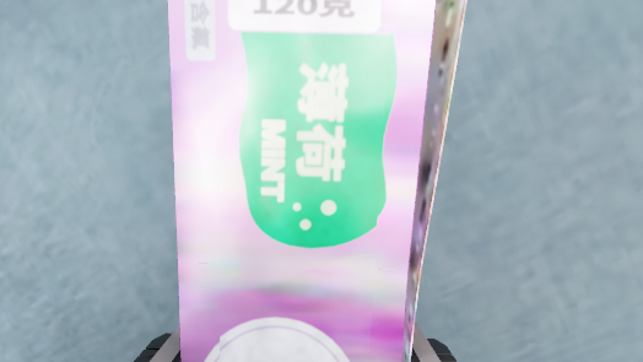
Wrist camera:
* **the purple carton at (290, 297) range from camera:** 11.7 cm
* **the spot at pixel (236, 307) depth value:** 11.7 cm
* **depth at the spot at pixel (306, 280):** 11.7 cm
* **the spot at pixel (347, 92) z distance from camera:** 11.4 cm
* **estimated depth of the spot at pixel (275, 38):** 11.2 cm
* **viewer distance to the spot at pixel (367, 9):** 11.2 cm
